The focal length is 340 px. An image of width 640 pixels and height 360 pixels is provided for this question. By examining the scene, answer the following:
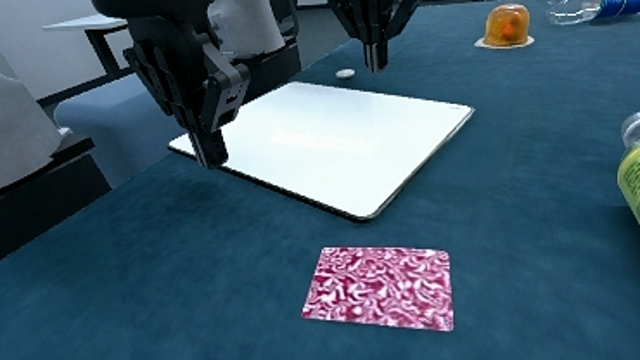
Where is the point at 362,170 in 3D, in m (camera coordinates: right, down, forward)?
(0.040, -0.008, 0.308)

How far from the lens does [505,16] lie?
52.9 cm

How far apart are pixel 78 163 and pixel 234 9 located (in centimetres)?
40.9

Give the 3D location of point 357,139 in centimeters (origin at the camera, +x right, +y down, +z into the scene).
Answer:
(4.1, -4.2, 35.8)

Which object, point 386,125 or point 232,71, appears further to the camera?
point 386,125

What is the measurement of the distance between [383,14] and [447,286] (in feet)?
1.16

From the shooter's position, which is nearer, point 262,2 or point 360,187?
point 360,187

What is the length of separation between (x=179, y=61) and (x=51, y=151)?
0.30 meters

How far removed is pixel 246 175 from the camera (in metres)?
0.33

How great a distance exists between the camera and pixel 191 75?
24.1cm

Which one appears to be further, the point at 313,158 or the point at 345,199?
the point at 313,158

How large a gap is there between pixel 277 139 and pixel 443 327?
269mm

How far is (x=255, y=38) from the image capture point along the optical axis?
714mm

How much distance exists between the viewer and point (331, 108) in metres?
0.44

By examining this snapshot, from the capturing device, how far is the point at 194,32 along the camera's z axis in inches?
8.69

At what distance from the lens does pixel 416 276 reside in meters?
0.21

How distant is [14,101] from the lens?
1.378ft
